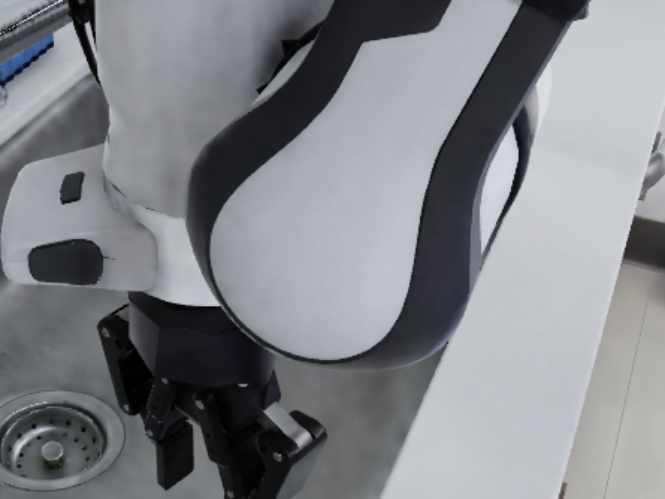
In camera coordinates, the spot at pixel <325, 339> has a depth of 38 cm.
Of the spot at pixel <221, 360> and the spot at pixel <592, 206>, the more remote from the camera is the spot at pixel <592, 206>.
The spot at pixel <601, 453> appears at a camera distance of 197 cm.
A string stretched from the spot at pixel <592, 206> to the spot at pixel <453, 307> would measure 65 cm.
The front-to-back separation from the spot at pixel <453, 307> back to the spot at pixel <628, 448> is 161 cm.
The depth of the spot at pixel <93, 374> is 100 cm.
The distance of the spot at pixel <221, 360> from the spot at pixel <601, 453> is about 154 cm.
